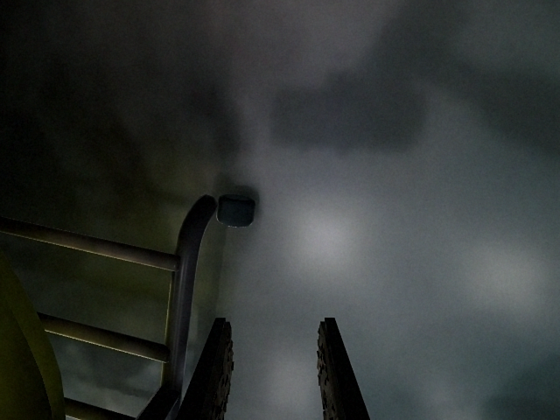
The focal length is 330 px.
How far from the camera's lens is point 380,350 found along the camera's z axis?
42.3 centimetres

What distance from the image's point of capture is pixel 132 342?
33.6cm

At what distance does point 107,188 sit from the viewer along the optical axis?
441 millimetres

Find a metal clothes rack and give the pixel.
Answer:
[180,304]

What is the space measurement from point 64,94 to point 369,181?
0.402m

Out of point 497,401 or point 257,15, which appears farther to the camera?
point 497,401

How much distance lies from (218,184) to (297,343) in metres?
0.235

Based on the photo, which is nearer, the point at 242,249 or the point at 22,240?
the point at 242,249

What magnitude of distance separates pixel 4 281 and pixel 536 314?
0.528 m

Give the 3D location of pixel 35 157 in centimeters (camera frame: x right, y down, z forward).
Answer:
(-33.3, -7.1, 44.9)

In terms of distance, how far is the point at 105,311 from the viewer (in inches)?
18.85

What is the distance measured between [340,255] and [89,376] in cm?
43.0

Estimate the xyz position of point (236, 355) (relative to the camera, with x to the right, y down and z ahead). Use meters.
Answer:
(-0.060, 0.202, 0.458)

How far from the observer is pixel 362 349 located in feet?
1.398

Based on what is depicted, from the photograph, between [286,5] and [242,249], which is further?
[242,249]

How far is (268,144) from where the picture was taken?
0.396 metres

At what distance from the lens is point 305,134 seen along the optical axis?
15.22 inches

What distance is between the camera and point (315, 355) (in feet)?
1.439
